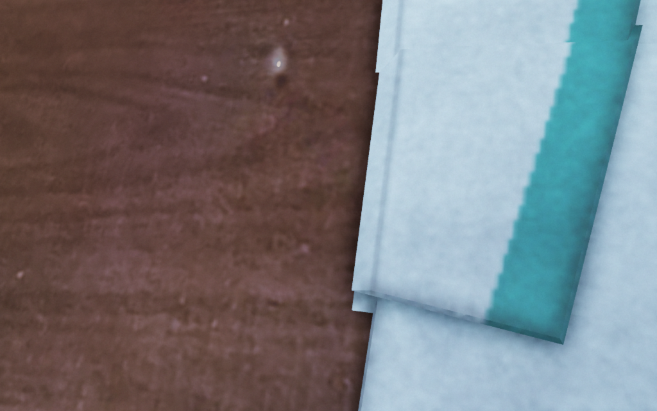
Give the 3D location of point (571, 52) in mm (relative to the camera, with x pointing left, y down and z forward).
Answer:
(-63, -39, 148)

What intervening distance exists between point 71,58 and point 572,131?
0.172 m

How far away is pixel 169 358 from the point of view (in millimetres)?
172

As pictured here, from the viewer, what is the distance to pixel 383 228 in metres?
0.153

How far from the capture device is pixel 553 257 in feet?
0.454

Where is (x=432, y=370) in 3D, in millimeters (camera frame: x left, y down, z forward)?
(-26, 41, 145)

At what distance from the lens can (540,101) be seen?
148 millimetres

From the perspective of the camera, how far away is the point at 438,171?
0.498ft

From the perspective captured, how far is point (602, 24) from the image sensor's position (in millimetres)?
148

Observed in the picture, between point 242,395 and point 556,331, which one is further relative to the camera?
point 242,395

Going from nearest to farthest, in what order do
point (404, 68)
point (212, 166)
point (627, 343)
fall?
point (627, 343), point (404, 68), point (212, 166)

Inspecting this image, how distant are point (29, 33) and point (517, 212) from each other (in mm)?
190

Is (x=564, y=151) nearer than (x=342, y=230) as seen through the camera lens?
Yes

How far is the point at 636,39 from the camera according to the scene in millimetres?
145

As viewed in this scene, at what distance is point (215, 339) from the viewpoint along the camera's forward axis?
0.554 ft

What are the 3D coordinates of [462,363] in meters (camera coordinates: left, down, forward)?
(-0.033, 0.039, 0.143)

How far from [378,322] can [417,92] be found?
0.063m

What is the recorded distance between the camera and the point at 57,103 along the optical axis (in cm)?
20.7

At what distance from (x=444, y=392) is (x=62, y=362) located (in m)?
0.119

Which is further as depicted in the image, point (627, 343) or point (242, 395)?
point (242, 395)

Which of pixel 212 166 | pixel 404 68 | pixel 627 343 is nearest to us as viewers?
pixel 627 343

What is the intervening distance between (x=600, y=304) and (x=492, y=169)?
0.041 meters
